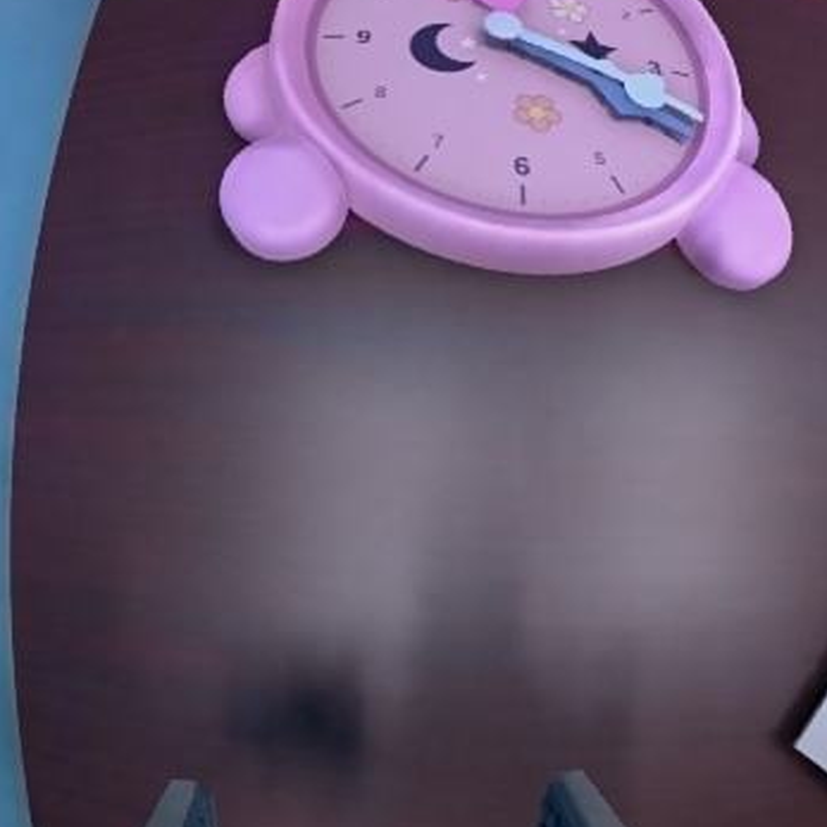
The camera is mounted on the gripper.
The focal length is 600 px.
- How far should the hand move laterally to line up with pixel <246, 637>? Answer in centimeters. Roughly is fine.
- Estimate: 3 centimetres left.
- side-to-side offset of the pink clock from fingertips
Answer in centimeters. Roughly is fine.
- Roughly 6 centimetres right.
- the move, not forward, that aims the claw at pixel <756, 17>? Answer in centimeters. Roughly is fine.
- The move is 18 centimetres right and 24 centimetres up.
